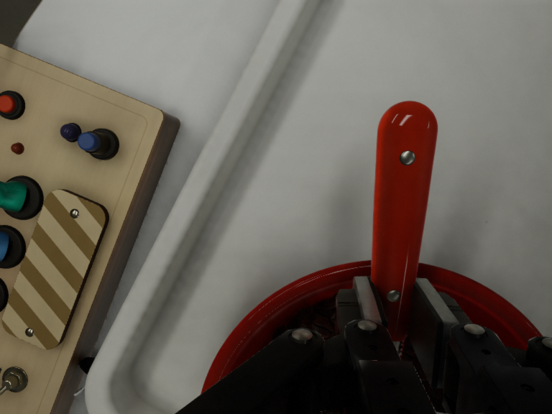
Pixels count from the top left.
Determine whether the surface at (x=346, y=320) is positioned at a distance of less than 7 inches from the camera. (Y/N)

Y

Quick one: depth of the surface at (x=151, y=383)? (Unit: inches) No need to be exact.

Close to 10 inches.

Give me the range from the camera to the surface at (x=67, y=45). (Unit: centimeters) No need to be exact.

Close to 25 centimeters.

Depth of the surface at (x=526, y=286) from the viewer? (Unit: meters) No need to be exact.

Approximately 0.23 meters.

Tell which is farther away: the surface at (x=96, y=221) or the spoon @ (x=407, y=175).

The surface at (x=96, y=221) is further away.

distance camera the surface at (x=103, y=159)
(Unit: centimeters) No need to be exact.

22 centimeters from the camera.

